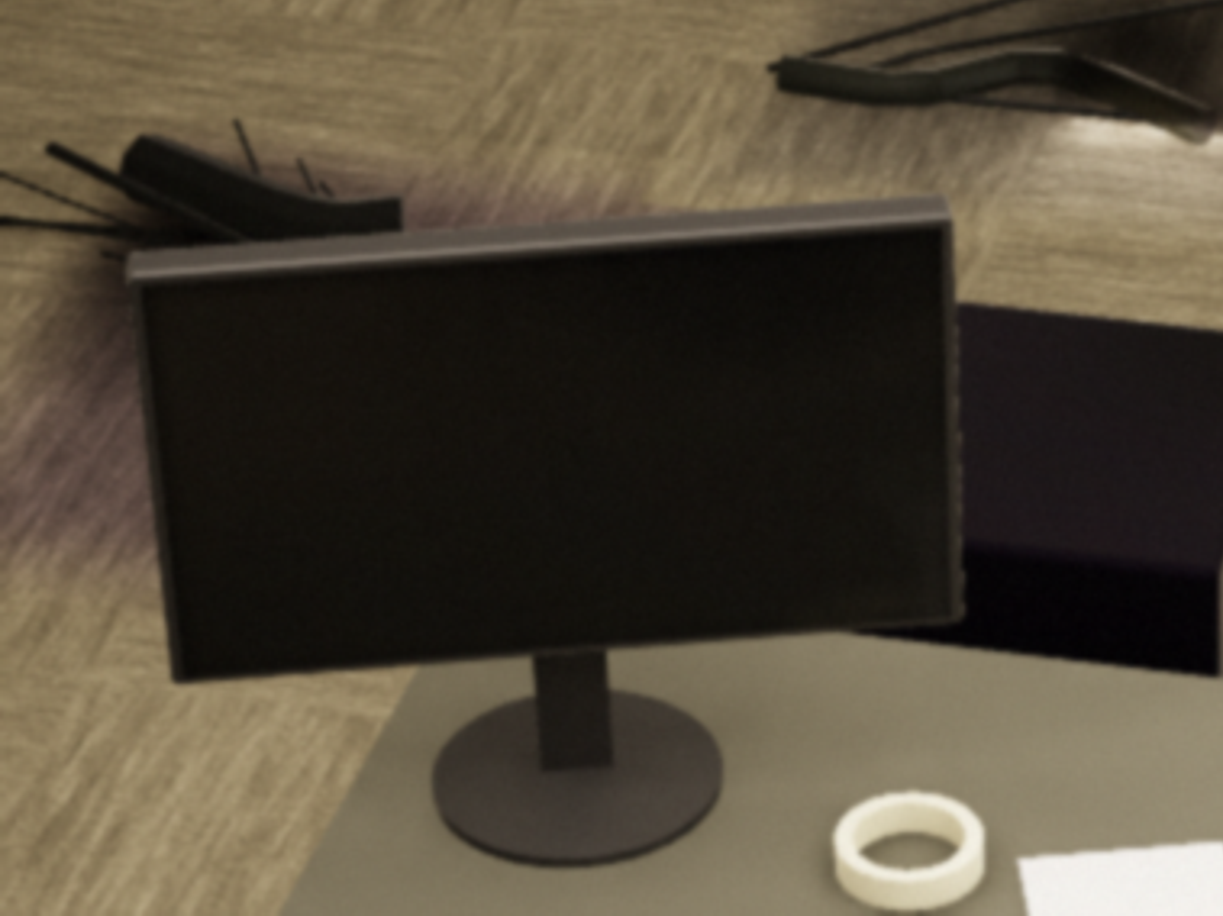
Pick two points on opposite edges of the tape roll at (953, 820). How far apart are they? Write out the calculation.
Physical size ≈ 9.9 cm
Edges: (836, 851), (984, 851)
Size in the image = 984 - 836 = 148 px
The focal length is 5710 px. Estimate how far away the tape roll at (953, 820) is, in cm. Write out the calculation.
Distance = focal length × physical size / size in the image = 5710 × 9.9 / 148 = 382.0 cm
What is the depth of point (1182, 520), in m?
4.211
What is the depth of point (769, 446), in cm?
376.2
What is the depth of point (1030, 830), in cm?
387.4
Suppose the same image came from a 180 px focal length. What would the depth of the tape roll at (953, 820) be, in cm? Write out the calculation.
Distance = focal length × physical size / size in the image = 180 × 9.9 / 148 = 12.0 cm
